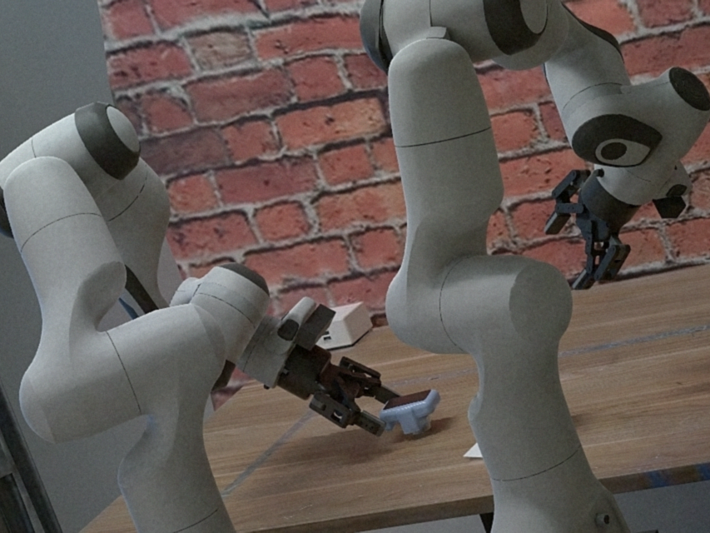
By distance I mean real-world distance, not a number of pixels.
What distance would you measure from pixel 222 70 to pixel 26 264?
1075 millimetres

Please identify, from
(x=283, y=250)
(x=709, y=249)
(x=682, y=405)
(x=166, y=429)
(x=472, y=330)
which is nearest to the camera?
(x=472, y=330)

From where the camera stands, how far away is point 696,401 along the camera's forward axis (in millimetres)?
4237

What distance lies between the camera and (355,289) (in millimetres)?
5088

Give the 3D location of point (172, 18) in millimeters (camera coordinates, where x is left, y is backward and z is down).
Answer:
(279, -5077, -379)

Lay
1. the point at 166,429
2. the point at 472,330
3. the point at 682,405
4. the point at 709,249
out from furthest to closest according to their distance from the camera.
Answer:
1. the point at 709,249
2. the point at 682,405
3. the point at 166,429
4. the point at 472,330

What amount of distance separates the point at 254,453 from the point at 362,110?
0.577 meters

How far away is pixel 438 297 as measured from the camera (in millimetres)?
3691

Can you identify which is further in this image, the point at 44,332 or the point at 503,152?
the point at 503,152

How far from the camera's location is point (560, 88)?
408.1 centimetres

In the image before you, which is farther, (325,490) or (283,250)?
(283,250)

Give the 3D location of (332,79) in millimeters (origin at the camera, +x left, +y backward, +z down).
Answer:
(34, -4950, -279)

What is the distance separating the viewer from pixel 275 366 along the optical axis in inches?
177.02

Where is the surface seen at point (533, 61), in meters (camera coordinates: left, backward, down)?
(-0.208, -3.880, -0.240)

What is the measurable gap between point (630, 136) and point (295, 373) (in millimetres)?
694

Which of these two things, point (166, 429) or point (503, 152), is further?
point (503, 152)

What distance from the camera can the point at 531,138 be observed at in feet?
15.845

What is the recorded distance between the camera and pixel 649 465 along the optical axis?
4.077m

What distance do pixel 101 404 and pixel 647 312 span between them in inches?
40.31

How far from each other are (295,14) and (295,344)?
64.6 centimetres

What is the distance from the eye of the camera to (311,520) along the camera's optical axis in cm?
433.7

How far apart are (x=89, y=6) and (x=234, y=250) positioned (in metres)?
0.951

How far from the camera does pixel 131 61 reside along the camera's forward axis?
5.138 meters
